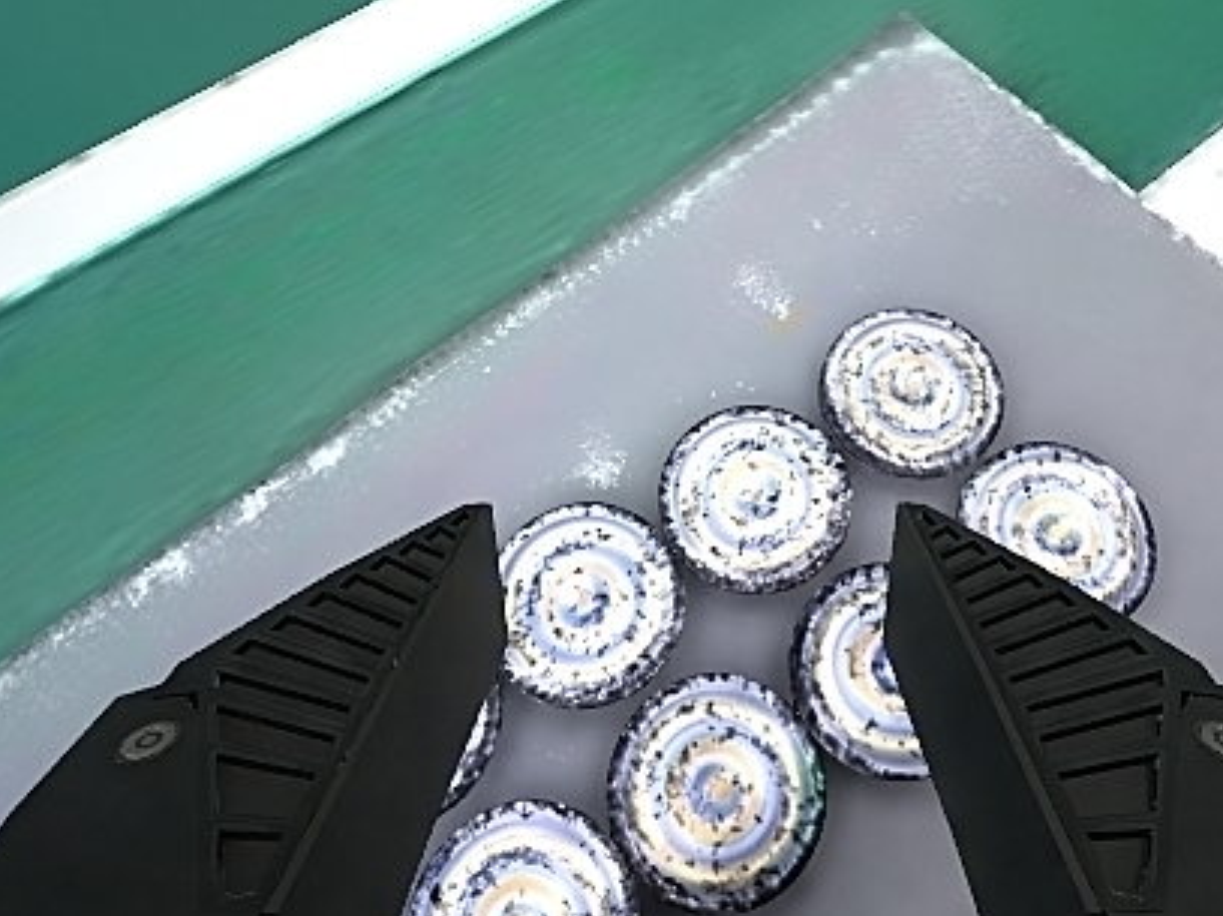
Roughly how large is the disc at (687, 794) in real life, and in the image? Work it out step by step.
Real size ~ 4.7 cm
Opposite edges: (607, 794), (825, 794)
Size in the image = 825 - 607 = 218 px
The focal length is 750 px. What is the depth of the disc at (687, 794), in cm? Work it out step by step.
Distance = focal length * real size / size in the image = 750 * 4.7 / 218 = 16.2 cm
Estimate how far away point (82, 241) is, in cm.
23.4
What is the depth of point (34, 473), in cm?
20.5
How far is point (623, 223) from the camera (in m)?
0.216
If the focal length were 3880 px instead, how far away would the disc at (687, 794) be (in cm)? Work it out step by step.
Distance = focal length * real size / size in the image = 3880 * 4.7 / 218 = 83.7 cm
